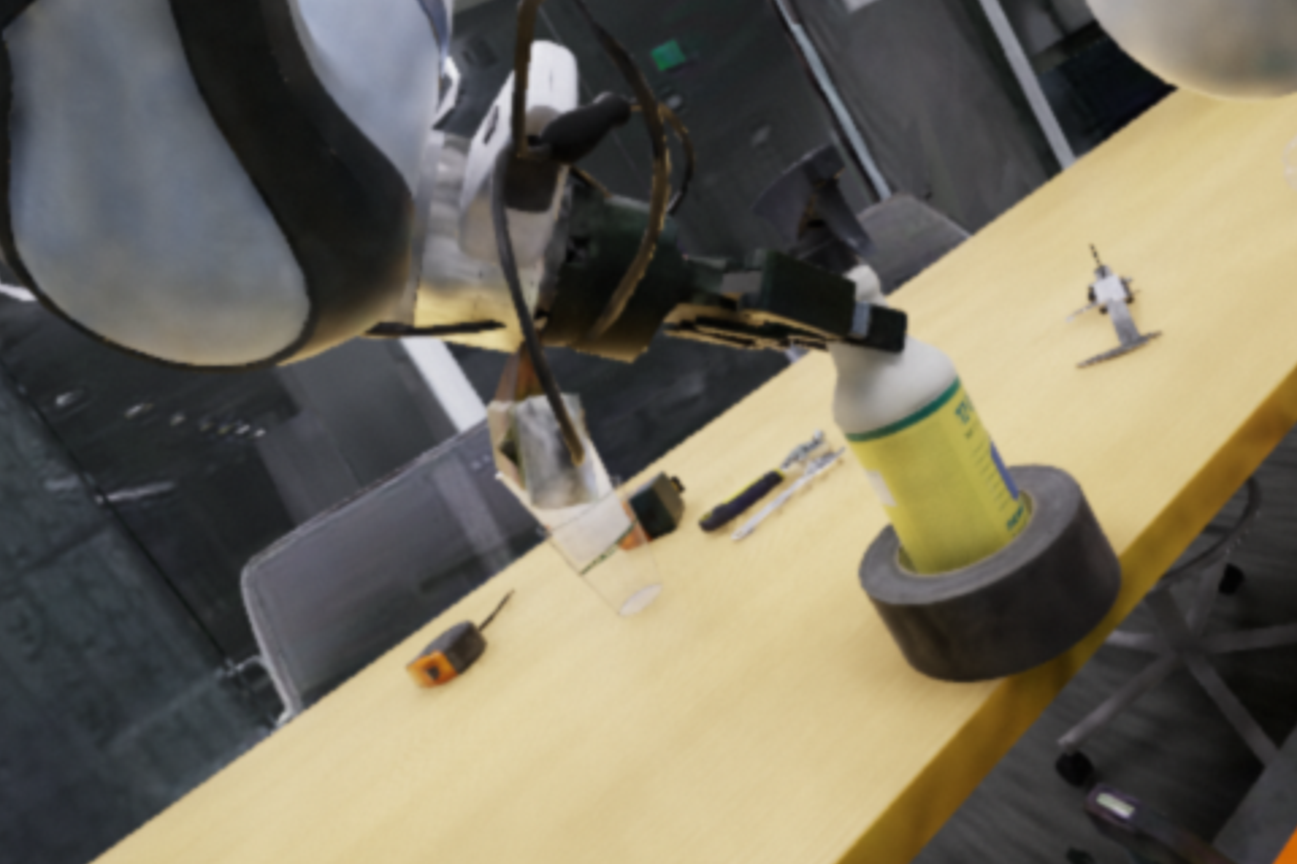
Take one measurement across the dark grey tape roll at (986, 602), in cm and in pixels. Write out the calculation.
Physical size: about 12.0 cm
Opposite edges: (888, 632), (1101, 525)
Apparent size = sqrt((1101 - 888)^2 + (632 - 525)^2) = 238 px
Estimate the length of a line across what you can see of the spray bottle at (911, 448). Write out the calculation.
Physical size: about 6.5 cm
Opposite edges: (864, 473), (977, 414)
Apparent size = sqrt((977 - 864)^2 + (473 - 414)^2) = 127 px
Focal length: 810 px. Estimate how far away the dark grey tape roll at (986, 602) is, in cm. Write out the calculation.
Distance = focal length * physical size / apparent size = 810 * 12.0 / 238 = 40.8 cm
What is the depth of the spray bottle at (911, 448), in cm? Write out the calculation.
Distance = focal length * physical size / apparent size = 810 * 6.5 / 127 = 41.5 cm
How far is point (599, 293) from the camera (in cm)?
34.4
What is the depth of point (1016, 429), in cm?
65.1
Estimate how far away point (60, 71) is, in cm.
15.9
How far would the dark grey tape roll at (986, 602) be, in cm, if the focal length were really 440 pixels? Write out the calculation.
Distance = focal length * physical size / apparent size = 440 * 12.0 / 238 = 22.2 cm
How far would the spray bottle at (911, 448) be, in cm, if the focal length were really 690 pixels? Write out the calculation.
Distance = focal length * physical size / apparent size = 690 * 6.5 / 127 = 35.3 cm
